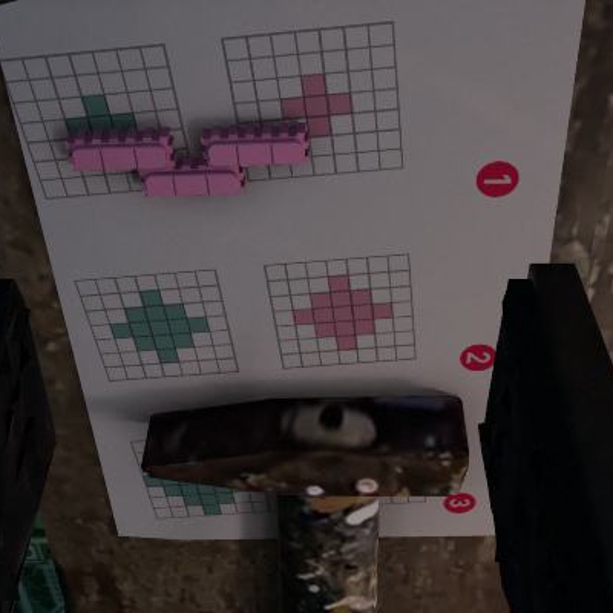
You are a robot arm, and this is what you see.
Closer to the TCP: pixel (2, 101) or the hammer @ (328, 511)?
Of pixel (2, 101) and the hammer, the one the claw is nearest to is pixel (2, 101).
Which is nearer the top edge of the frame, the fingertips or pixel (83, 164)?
Pixel (83, 164) is closer to the top edge than the fingertips.
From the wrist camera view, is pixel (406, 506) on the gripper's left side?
No
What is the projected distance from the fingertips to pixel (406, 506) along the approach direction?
The remaining forward travel before the fingers are even with pixel (406, 506) is 11.6 cm.
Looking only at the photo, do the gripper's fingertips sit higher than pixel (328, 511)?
Yes.
